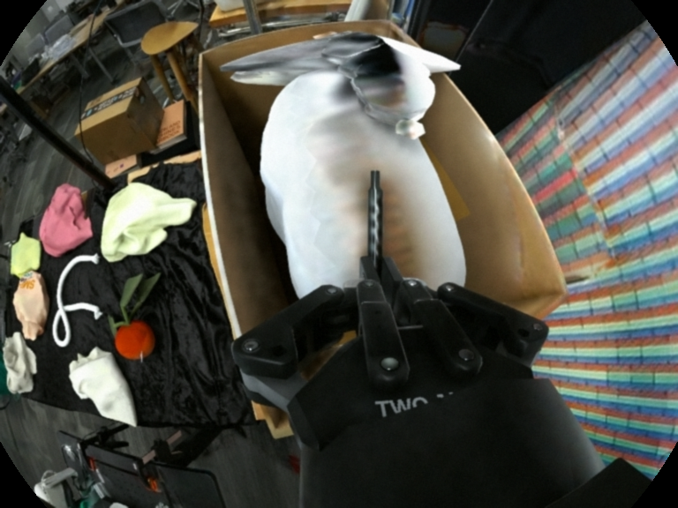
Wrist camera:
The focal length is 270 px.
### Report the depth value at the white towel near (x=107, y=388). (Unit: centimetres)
35

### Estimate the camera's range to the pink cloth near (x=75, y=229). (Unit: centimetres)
43

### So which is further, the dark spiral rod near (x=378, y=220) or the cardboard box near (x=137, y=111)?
cardboard box

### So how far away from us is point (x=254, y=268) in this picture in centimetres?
27

